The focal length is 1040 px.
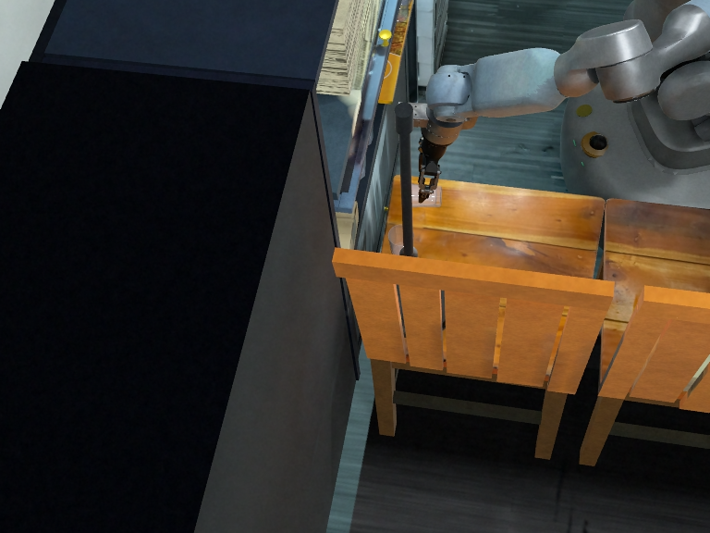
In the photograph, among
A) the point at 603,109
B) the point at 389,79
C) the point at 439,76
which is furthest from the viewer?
the point at 603,109

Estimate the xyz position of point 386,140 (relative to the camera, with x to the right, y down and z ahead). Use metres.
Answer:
(0.076, -0.300, 2.478)

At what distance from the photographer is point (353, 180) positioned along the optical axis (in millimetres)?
1881

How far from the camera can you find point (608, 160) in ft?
7.943

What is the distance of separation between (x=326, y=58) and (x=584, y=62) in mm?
469

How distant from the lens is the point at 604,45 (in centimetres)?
158.8

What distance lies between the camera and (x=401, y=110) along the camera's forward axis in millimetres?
1477

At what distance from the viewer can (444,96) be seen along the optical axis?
72.68 inches

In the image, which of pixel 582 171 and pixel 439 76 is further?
pixel 582 171

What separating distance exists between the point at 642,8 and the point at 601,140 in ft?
1.361

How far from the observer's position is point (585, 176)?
8.039 feet

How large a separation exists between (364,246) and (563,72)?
0.780 metres

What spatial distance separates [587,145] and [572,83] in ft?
2.632

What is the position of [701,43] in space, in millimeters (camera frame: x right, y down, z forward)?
(548, -352, 1653)

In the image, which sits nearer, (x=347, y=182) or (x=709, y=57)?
(x=347, y=182)

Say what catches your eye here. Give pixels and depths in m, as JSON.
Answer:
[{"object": "black round stand", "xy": [400, 117], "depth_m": 1.472}]

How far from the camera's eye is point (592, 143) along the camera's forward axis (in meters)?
2.439

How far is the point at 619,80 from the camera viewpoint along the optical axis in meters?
1.596
